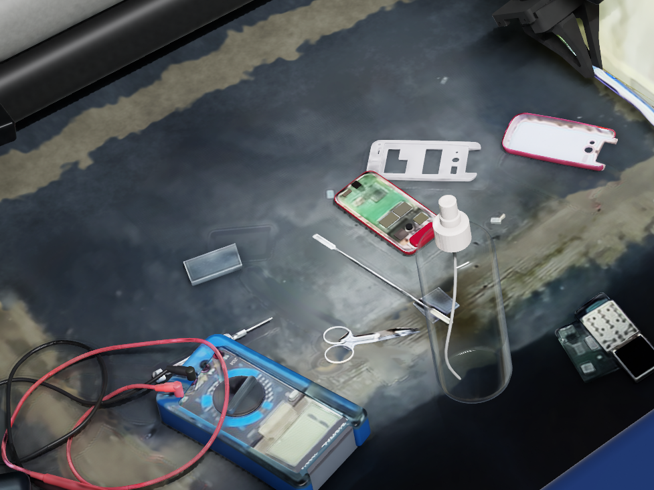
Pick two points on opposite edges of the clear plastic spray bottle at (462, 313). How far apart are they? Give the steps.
True span ≈ 6.8 cm
Edge pixels: (425, 319), (503, 308)
Span in the image = √((503 - 425)² + (319 - 308)²) = 79 px
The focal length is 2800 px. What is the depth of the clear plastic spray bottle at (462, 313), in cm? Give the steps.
Depth = focal length · true span / span in the image = 2800 · 6.8 / 79 = 241.0 cm
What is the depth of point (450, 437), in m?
2.45
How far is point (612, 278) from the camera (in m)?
2.56
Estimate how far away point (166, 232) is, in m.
2.66
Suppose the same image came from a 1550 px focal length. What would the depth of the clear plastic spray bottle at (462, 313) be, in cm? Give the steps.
Depth = focal length · true span / span in the image = 1550 · 6.8 / 79 = 133.4 cm
